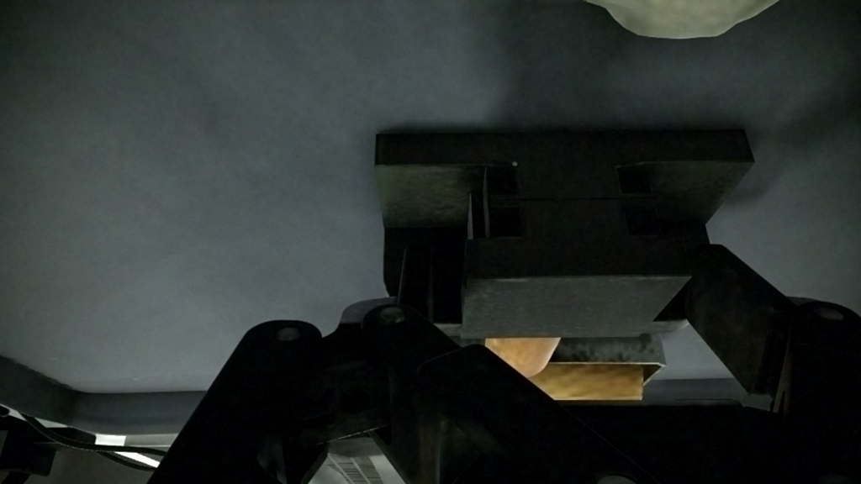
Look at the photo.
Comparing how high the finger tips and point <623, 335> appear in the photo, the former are higher.
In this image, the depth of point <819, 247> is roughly 23 cm.
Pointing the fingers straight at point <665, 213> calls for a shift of 4 cm right and 1 cm up.
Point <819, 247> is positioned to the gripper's right.
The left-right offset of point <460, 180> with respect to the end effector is 3 cm left.
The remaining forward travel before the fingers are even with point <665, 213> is 2 cm.
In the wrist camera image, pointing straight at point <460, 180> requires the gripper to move up.
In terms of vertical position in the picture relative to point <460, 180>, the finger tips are further down.
